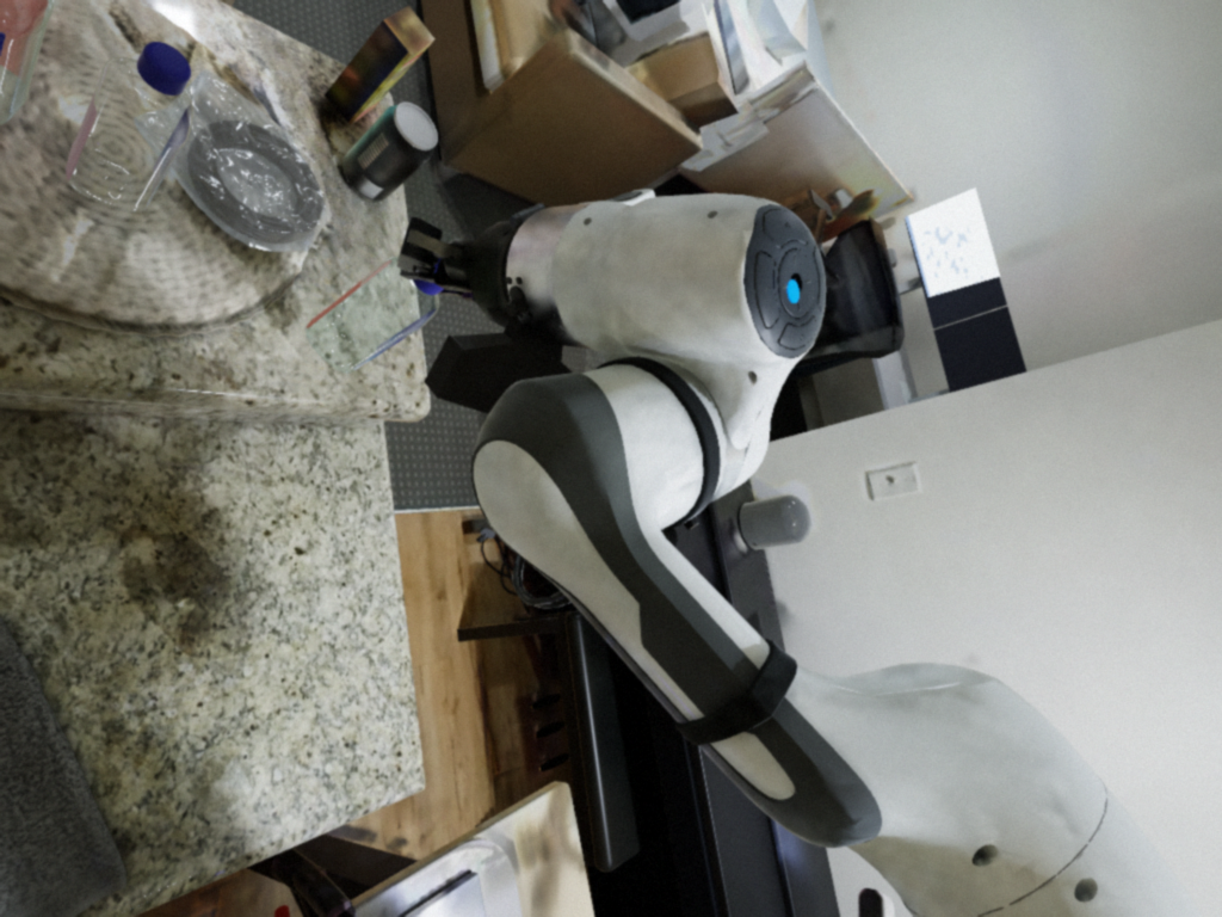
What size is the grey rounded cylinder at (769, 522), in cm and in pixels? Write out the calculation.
Actual size ≈ 18.5 cm
Endpoints: (738, 529), (810, 515)
Size in pixels = √((810 - 738)² + (529 - 515)²) = 73 px
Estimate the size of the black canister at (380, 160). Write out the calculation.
Actual size ≈ 12.9 cm
Endpoints: (353, 188), (427, 114)
Size in pixels = √((427 - 353)² + (188 - 114)²) = 105 px
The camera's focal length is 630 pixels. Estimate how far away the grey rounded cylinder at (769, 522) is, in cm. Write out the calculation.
Depth = focal length · actual size / size in pixels = 630 · 18.5 / 73 = 159.7 cm
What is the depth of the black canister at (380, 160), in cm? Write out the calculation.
Depth = focal length · actual size / size in pixels = 630 · 12.9 / 105 = 77.4 cm
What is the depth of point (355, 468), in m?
0.833
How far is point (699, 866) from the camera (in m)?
1.387
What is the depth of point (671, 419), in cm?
31.5
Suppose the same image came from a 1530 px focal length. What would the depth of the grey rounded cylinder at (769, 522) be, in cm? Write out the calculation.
Depth = focal length · actual size / size in pixels = 1530 · 18.5 / 73 = 387.7 cm
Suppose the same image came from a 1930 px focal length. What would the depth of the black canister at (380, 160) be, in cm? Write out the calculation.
Depth = focal length · actual size / size in pixels = 1930 · 12.9 / 105 = 237.1 cm
